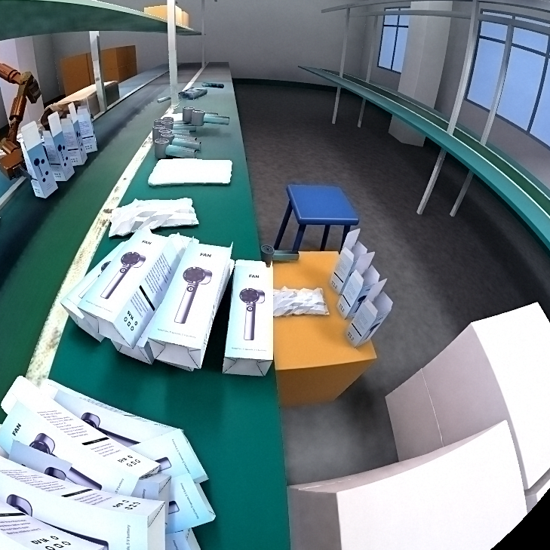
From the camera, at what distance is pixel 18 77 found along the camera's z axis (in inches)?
22.38

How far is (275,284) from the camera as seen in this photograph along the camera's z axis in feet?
3.024

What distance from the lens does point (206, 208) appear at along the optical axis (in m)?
0.626

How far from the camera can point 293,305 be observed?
2.748 feet

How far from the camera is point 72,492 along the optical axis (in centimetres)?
12.5

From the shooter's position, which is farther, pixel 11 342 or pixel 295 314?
pixel 295 314

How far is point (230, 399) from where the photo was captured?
0.347m

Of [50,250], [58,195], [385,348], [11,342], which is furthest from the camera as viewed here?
[385,348]

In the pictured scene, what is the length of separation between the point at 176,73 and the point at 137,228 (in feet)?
3.882

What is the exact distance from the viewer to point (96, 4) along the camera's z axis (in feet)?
1.084

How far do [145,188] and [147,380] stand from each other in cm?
52.9

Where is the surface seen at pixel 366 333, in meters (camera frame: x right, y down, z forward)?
(0.252, 0.162, 0.730)

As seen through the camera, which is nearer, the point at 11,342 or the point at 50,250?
the point at 11,342

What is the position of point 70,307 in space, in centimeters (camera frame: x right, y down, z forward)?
(-29.7, 5.8, 33.0)

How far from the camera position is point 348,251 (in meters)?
0.810

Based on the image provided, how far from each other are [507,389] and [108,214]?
1.125 meters

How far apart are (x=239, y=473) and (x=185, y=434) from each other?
8.4 centimetres

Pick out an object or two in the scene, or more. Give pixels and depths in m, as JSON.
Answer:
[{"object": "carton", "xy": [40, 185], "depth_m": 0.538}]
